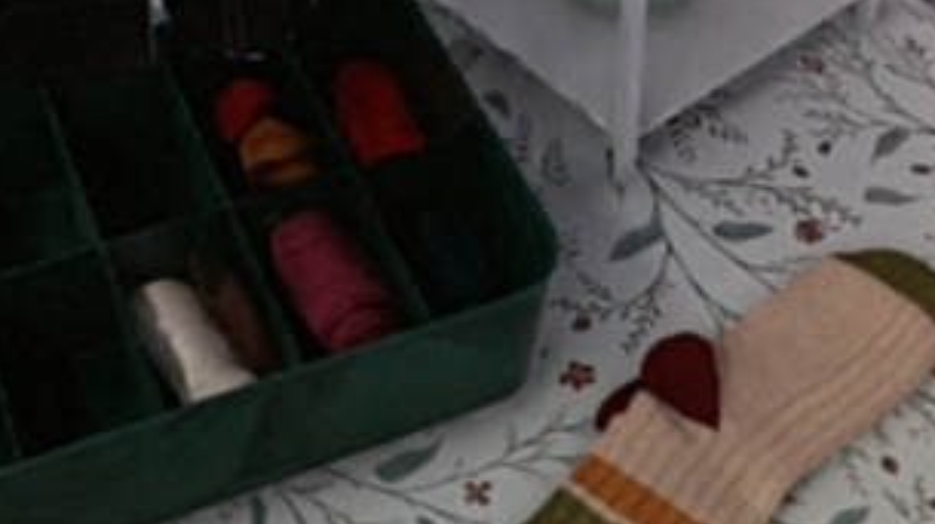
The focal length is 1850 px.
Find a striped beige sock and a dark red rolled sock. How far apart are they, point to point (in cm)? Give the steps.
Striped beige sock: pixel (691, 497), depth ~ 81.2 cm
Dark red rolled sock: pixel (332, 262), depth ~ 83.1 cm
Difference in the image plane ~ 19.1 cm
Depth difference = 83.1 - 81.2 = 1.9 cm
Total distance = sqrt(difference in the image plane**2 + depth difference**2) = sqrt(19.1**2 + 1.9**2) = 19.2 cm
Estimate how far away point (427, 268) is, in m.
0.873
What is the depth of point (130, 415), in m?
0.843
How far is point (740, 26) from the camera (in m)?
1.003
